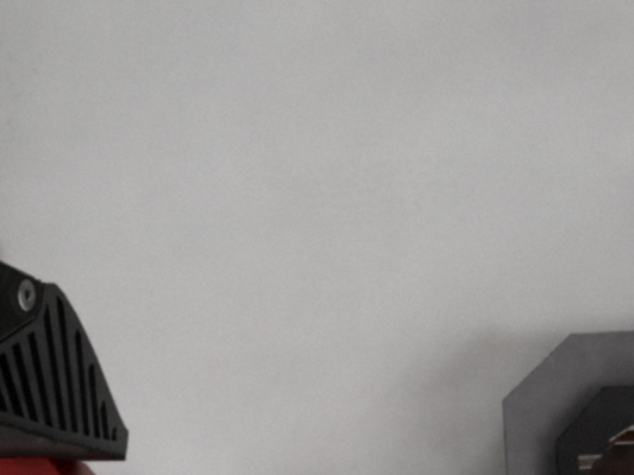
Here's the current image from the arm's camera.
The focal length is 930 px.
Measure how much further back the point at (74, 31) is relative to the point at (274, 430). Answer in cm. Answer: 6.0
So is the point at (490, 236) further from the camera than 20 centimetres, would you say? Answer: yes
How far is the point at (368, 11) from where the picture was taken (cm)? Answer: 31.8
